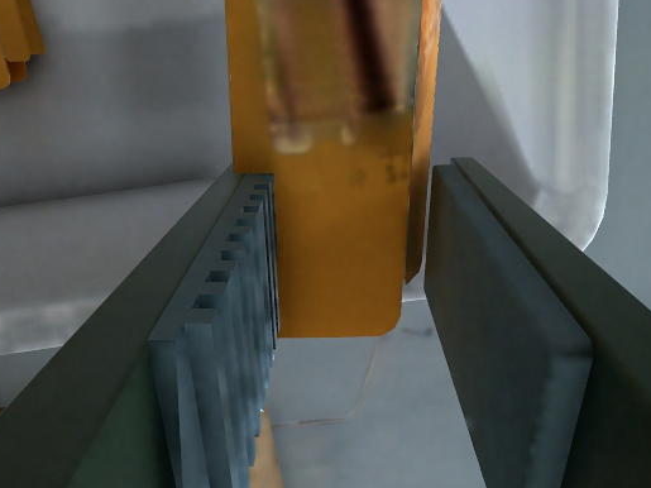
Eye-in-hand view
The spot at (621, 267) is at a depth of 21.6 cm.
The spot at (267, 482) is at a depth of 21.6 cm.
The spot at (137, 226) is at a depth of 15.4 cm.
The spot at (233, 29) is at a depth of 6.2 cm.
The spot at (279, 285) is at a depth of 7.5 cm.
